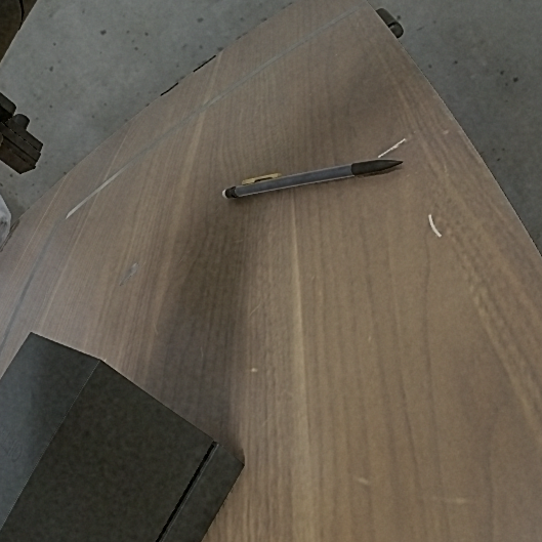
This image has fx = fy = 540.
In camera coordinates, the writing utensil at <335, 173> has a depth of 31.1 cm.
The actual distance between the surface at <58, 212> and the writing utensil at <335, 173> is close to 55.3 cm.
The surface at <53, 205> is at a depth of 80.5 cm.
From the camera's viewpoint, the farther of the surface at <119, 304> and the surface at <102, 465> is the surface at <119, 304>.
